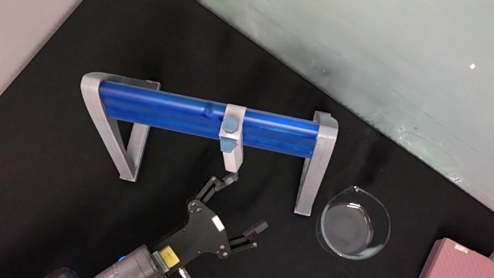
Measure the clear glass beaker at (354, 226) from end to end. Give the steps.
Real size: about 9.4 cm
Opposite edges: (326, 205), (382, 248)
Size in the image = sqrt((382 - 326)^2 + (248 - 205)^2) = 71 px
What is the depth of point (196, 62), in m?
0.947
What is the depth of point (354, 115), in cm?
92.2
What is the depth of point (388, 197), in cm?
89.3
